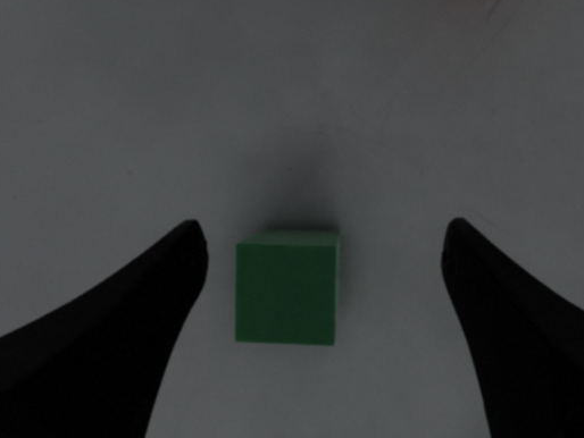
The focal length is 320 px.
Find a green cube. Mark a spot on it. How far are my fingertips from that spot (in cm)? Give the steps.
Where the fingertips would meet: pixel (324, 247), depth ≈ 11.9 cm
Green cube: pixel (277, 286), depth ≈ 15.9 cm
Ahead = object depth - fingertip depth = 15.9 - 11.9 = 4.0 cm
Right of the fingertips ≈ -2.5 cm
Down from the fingertips ≈ 2.6 cm
Straight-line distance = √(ahead² + right² + down²) = √(4.0² + (-2.5)² + 2.6²) = 5.4 cm
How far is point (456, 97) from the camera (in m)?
0.201
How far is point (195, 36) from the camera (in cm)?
20.7
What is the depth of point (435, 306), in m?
0.206
